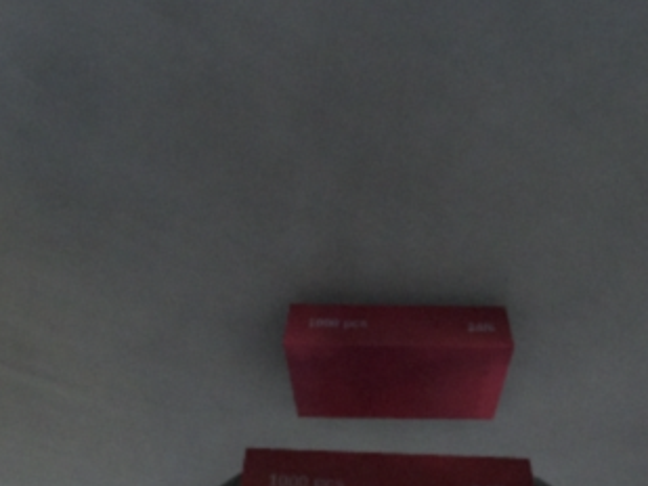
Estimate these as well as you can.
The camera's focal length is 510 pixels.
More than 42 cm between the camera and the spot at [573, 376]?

Nope

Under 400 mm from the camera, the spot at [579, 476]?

Yep

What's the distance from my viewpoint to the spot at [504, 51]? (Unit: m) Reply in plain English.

The depth of the spot at [504, 51] is 0.111 m.

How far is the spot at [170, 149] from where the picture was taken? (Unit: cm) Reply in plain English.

From the viewpoint of this photo, the spot at [170, 149] is 13.8 cm away.

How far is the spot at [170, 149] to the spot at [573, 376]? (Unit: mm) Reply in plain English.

The straight-line distance between the spot at [170, 149] and the spot at [573, 376] is 150 mm.

